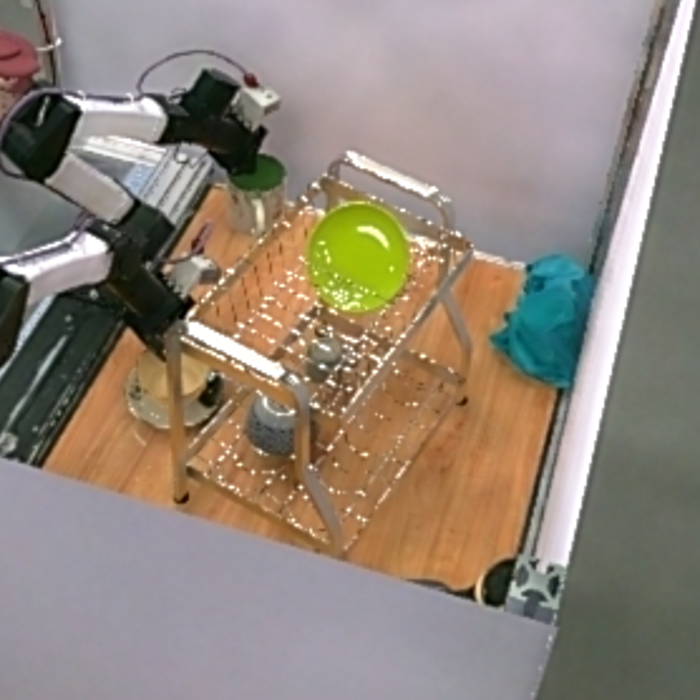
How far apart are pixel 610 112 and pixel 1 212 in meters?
1.071

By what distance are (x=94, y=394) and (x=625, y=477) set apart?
1.361m

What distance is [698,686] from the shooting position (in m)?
2.559

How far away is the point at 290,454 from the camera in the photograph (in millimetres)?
1879

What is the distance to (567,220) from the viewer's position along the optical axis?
86.73 inches

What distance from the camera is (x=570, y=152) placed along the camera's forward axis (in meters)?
2.086

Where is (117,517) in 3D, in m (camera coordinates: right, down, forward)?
(-0.147, 0.104, 0.825)

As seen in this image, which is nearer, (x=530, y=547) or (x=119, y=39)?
(x=530, y=547)

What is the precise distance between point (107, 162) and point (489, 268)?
734mm

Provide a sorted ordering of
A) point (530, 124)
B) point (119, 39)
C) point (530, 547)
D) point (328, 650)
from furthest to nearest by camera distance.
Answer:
point (119, 39) > point (530, 124) > point (530, 547) > point (328, 650)

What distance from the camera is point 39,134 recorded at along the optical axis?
179.6 centimetres

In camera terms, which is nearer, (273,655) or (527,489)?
(273,655)

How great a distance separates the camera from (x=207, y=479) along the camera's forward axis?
1.825 metres

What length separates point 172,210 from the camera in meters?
2.265

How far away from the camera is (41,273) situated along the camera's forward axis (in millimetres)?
1627

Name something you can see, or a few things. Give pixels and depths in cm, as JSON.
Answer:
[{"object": "silver metal dish rack", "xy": [263, 368], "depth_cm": 151.7}, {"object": "green plate", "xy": [351, 250], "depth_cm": 173.2}, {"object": "teal cloth", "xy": [552, 290], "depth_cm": 207.0}]

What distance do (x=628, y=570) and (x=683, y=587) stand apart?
121 millimetres

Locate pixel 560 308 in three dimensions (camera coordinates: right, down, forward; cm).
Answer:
(34.2, -6.8, 202.4)
